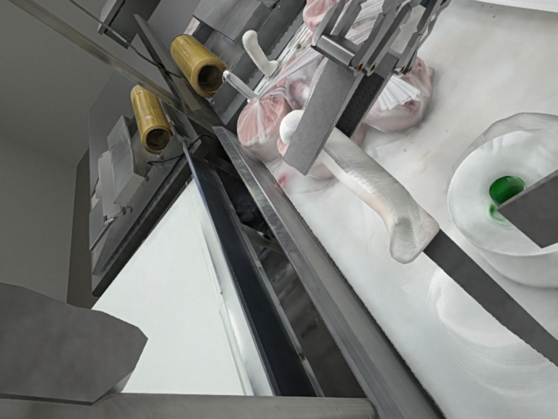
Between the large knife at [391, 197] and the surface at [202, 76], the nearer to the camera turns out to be the large knife at [391, 197].
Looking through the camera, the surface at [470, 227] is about 0.318 metres away.
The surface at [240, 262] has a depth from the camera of 0.648 metres.
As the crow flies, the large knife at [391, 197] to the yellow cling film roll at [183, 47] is 0.992 metres.
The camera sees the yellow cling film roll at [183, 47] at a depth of 1.023 metres.
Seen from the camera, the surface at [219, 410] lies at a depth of 0.202 metres.
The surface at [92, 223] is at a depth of 1.303 metres.
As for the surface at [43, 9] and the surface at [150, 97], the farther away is the surface at [150, 97].
